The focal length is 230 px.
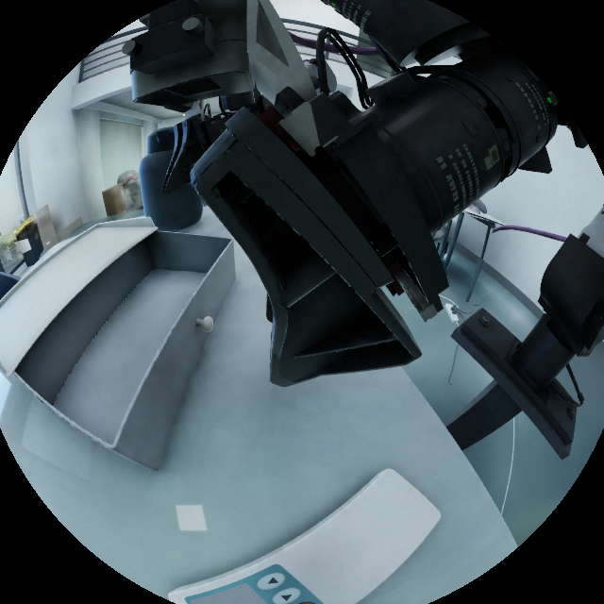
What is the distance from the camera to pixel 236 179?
0.122 feet

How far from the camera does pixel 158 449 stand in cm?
10.4

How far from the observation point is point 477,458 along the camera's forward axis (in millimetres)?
652

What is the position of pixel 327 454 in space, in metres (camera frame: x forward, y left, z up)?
(0.130, -0.018, -0.105)

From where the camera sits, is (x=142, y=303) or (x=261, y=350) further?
(x=142, y=303)

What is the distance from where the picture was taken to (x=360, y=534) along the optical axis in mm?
72

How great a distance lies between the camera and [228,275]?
24.9cm

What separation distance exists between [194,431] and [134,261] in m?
0.224

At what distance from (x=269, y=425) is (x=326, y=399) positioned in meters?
0.049

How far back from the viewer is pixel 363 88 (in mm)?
69

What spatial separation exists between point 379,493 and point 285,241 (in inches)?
5.60

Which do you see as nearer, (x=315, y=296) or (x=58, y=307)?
(x=315, y=296)

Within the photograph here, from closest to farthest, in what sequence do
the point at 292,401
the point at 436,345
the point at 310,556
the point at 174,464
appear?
the point at 310,556 → the point at 174,464 → the point at 292,401 → the point at 436,345

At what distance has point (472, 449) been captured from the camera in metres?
0.693

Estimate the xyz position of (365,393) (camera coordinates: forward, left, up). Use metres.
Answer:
(0.172, -0.053, -0.076)

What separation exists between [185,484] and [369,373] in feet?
0.566

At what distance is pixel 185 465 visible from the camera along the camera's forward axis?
10.9cm
